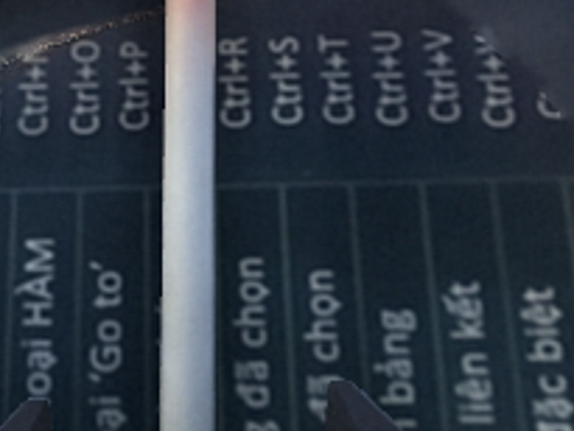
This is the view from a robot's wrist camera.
How far from the camera would you say the spot at x=522, y=18 is?
(A) 3 in
(B) 6 in
(C) 2 in
B
Estimate the real-world distance between the spot at x=522, y=18 and the spot at x=130, y=113.
(A) 3 in
(B) 5 in
(C) 2 in
(D) 1 in
A
distance camera the spot at x=149, y=4
(A) 3 in
(B) 5 in
(C) 21 in
(D) 11 in
B
For this image, determine the depth of the spot at x=130, y=113.
(A) 5 in
(B) 3 in
A
Quick one: depth of the spot at x=161, y=32?
(A) 5 in
(B) 16 in
(C) 9 in
A
The spot at x=127, y=309 — depth?
(A) 5 in
(B) 8 in
A
